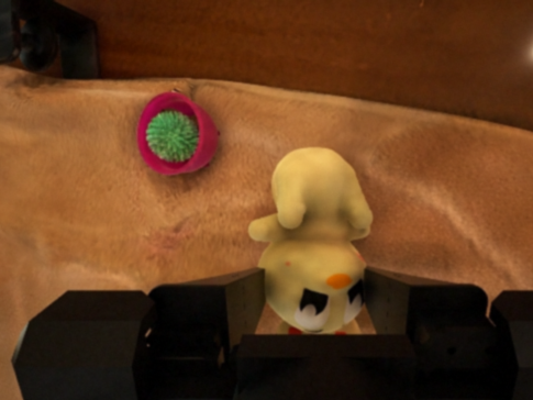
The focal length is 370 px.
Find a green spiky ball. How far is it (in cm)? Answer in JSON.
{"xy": [180, 146], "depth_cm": 27.1}
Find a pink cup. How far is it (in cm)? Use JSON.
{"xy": [151, 110], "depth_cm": 27.6}
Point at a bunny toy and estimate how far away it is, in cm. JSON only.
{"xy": [296, 288], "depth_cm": 17.8}
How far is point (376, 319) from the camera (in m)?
0.171
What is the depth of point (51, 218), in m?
0.359
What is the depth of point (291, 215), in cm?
17.6
